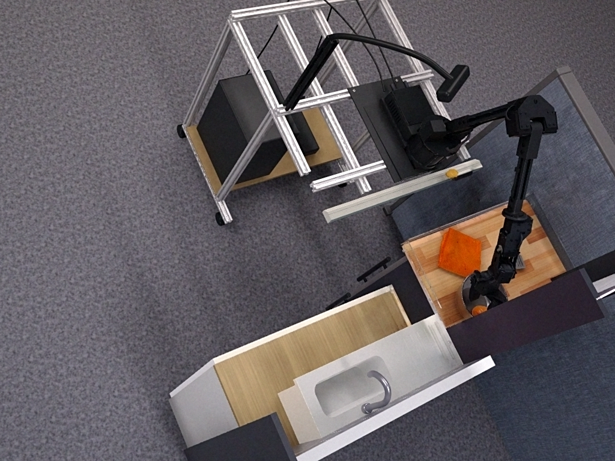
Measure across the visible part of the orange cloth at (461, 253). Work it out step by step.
Real span ≈ 10.3 cm
Opposite edges: (440, 246), (480, 261)
Apparent span = √((480 − 440)² + (261 − 246)²) = 43 px
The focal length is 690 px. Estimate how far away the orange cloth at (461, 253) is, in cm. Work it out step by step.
Depth = focal length × real span ÷ apparent span = 690 × 10.3 ÷ 43 = 165.3 cm
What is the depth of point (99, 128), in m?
2.027
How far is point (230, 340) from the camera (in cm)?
194.0
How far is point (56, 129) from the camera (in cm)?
197.6
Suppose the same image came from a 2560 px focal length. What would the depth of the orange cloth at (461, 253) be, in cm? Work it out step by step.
Depth = focal length × real span ÷ apparent span = 2560 × 10.3 ÷ 43 = 613.2 cm
